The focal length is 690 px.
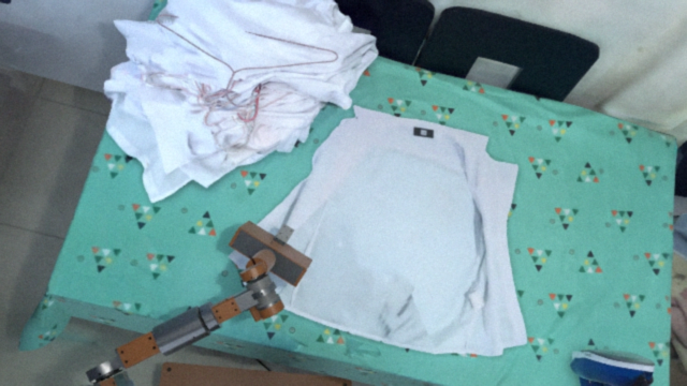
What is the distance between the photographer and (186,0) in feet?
5.298

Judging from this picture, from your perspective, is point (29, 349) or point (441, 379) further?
point (29, 349)

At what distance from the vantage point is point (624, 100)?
1828mm

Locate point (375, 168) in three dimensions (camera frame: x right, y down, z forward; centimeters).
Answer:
(7.8, -5.9, 169.5)

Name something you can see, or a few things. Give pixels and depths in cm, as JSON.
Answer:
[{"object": "black chair", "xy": [542, 57], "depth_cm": 173.2}]

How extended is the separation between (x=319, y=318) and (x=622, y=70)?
98.1 centimetres

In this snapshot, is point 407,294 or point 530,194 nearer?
point 407,294

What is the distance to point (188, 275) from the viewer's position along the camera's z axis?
5.036 feet

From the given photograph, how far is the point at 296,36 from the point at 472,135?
51.8 cm

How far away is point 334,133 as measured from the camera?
170.4 cm

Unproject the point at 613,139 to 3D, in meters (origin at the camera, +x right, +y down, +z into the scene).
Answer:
(0.721, -0.142, 1.849)

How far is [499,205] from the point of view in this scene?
1.718 metres

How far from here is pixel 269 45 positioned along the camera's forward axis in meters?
1.568

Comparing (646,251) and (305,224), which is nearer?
(305,224)

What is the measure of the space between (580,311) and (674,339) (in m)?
0.454

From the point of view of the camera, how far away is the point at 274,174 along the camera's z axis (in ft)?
5.412

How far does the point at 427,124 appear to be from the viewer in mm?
1756

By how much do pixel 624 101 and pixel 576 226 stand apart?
373mm
